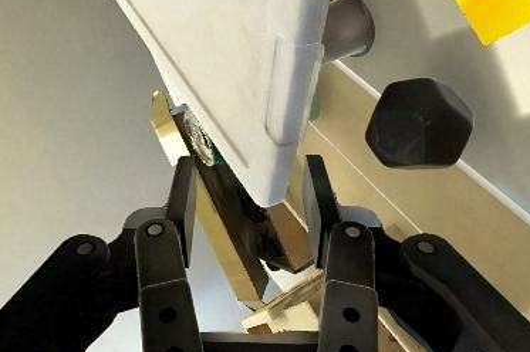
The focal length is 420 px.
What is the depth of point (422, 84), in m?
0.250
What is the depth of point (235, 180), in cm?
60.1
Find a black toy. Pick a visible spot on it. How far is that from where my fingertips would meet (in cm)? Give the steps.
Where the fingertips would meet: pixel (249, 175), depth ~ 16.5 cm
Black toy: pixel (426, 110), depth ~ 23.8 cm
Forward = object depth - fingertip depth = 23.8 - 16.5 = 7.3 cm
Right of the fingertips ~ 10.2 cm
Down from the fingertips ~ -2.7 cm
Straight-line distance = sqrt(forward**2 + right**2 + down**2) = sqrt(7.3**2 + 10.2**2 + (-2.7)**2) = 12.8 cm
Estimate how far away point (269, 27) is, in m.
0.178
